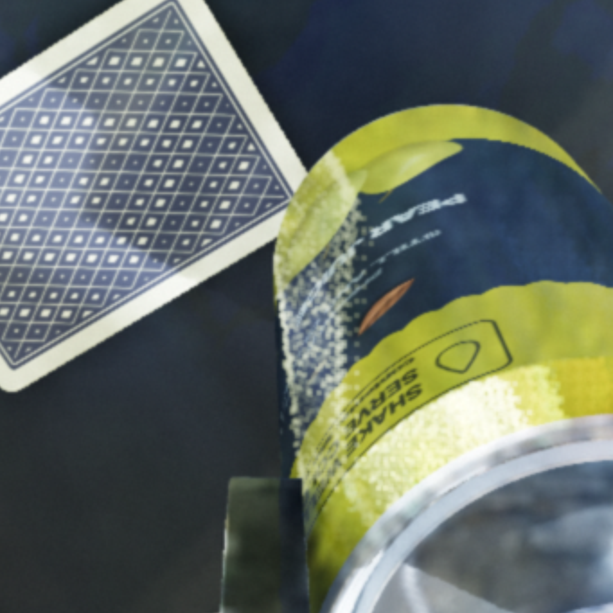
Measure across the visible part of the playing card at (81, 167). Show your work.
Physical size ~ 6.3 cm
Opposite edges: (17, 68), (167, 301)
Apparent size = sqrt((167 - 17)**2 + (301 - 68)**2) = 277 px
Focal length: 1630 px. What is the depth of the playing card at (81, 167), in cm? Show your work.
Distance = focal length * physical size / apparent size = 1630 * 6.3 / 277 = 37.1 cm
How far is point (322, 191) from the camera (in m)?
0.25
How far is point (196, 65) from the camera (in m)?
0.36
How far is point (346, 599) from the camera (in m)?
0.14
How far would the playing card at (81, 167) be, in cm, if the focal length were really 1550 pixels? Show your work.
Distance = focal length * physical size / apparent size = 1550 * 6.3 / 277 = 35.3 cm
